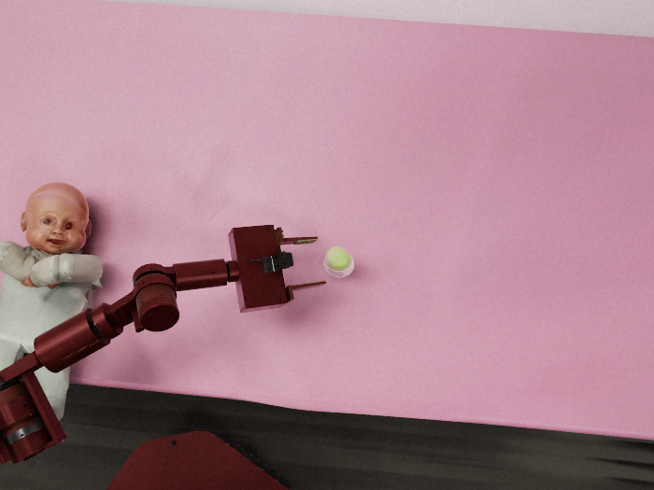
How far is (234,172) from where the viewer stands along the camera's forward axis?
125.3 cm

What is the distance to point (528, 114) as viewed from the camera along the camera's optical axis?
4.100 feet

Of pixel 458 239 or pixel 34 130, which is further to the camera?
pixel 34 130

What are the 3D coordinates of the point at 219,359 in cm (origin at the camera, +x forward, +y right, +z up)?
(117.3, -20.3, -21.6)

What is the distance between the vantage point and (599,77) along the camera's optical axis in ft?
4.133

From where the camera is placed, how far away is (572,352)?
1145mm

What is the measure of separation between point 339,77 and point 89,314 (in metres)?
0.673

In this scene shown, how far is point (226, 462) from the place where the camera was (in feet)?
5.231

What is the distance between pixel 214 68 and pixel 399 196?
1.542 ft

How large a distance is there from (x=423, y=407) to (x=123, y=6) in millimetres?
1034

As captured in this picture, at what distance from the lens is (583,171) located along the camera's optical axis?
1.219m

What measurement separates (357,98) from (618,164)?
20.89 inches

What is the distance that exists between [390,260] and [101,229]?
1.882ft

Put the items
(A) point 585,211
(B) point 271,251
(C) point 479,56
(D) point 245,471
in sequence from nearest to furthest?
1. (B) point 271,251
2. (A) point 585,211
3. (C) point 479,56
4. (D) point 245,471

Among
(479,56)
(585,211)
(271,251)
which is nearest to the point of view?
(271,251)

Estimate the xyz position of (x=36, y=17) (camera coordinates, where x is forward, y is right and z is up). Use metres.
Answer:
(1.350, -0.620, 0.487)

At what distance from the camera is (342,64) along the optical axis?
1292 millimetres

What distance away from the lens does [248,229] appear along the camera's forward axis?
107.7cm

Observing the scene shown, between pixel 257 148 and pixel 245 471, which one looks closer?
pixel 257 148

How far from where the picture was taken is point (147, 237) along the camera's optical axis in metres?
1.232

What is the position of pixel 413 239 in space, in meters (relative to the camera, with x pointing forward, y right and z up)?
(1.205, 0.167, 0.011)

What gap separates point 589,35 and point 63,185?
1.079 meters
